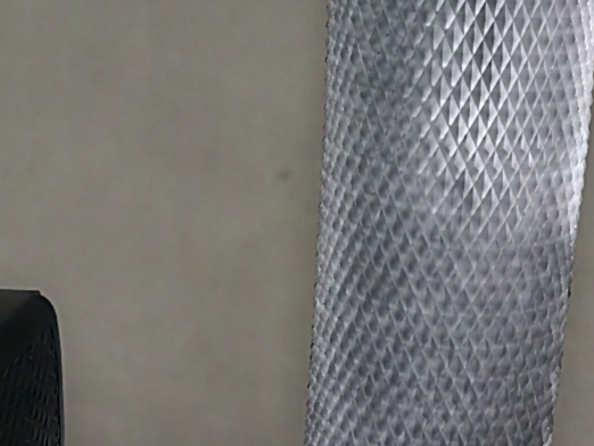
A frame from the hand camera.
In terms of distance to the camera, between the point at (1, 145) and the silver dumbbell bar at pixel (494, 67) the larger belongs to the point at (1, 145).
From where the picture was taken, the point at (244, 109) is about 7 in away.
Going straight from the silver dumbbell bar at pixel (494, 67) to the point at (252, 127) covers 3 in.
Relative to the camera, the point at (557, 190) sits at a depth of 5 in.
